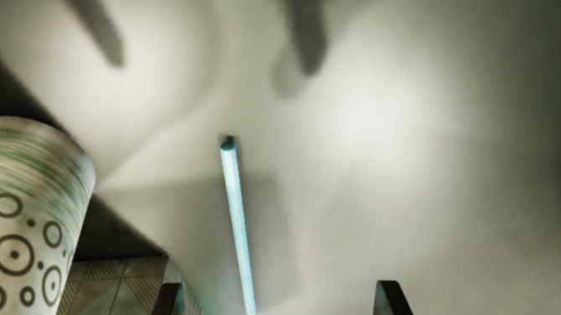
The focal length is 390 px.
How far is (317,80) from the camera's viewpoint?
0.159m

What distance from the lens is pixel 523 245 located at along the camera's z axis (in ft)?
0.776

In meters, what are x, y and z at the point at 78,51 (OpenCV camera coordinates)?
(-0.078, -0.041, 0.150)

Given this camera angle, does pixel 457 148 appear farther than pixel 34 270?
Yes

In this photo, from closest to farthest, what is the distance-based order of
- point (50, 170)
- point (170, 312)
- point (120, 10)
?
point (170, 312), point (120, 10), point (50, 170)

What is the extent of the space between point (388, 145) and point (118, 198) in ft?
0.467

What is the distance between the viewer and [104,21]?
142mm

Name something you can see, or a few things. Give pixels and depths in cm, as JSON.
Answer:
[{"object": "blue pencil", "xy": [225, 146], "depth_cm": 17.8}]

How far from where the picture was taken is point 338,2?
0.453 ft

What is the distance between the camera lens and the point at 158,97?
16.5 centimetres

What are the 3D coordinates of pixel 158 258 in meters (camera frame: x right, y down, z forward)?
(-0.076, 0.063, 0.242)

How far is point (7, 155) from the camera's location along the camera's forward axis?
0.151 meters

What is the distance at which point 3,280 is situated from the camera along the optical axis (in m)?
0.124

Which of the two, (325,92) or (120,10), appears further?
(325,92)

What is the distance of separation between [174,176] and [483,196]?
0.159 meters

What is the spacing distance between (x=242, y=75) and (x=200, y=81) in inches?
0.70

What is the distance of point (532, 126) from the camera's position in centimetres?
17.6

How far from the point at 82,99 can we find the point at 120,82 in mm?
21
